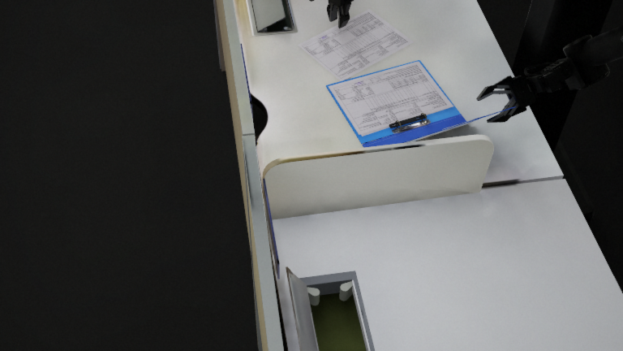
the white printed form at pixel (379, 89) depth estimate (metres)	2.20
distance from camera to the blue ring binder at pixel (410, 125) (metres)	2.11
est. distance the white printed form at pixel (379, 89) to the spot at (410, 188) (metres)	0.41
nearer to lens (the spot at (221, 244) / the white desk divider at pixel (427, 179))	white desk divider at pixel (427, 179)
